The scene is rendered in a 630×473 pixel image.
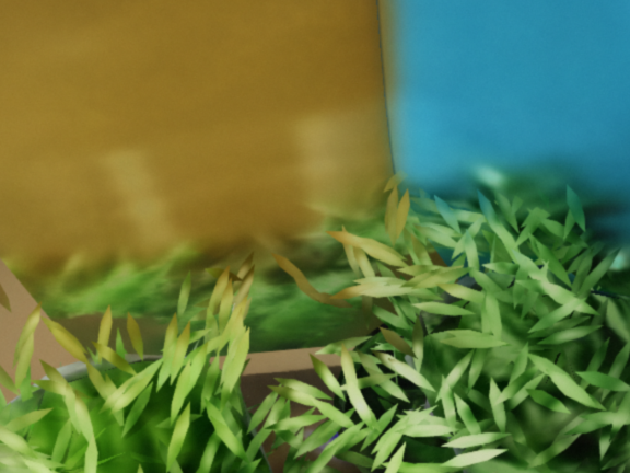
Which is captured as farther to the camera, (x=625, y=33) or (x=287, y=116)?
(x=287, y=116)

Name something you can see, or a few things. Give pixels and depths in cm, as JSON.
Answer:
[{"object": "green plant", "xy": [140, 459], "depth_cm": 36.1}]

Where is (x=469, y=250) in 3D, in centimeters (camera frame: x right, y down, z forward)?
(5.6, 0.5, 37.1)

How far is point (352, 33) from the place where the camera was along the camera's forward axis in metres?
0.325

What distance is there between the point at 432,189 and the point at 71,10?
158 millimetres

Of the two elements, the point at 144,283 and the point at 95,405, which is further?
the point at 144,283

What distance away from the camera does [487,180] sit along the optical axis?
369mm

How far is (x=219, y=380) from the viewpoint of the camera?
36.0 centimetres

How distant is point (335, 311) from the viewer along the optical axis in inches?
20.12

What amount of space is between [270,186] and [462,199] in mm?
75

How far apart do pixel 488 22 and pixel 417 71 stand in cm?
4.1

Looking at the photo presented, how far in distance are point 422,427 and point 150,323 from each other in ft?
0.687

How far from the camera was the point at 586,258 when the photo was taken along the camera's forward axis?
369 millimetres

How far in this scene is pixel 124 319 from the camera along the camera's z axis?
19.80 inches

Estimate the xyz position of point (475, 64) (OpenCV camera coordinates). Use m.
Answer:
(0.048, -0.052, 0.310)

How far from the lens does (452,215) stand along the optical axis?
1.261 ft

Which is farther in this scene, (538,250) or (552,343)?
(538,250)

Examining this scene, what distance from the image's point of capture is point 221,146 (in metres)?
0.375
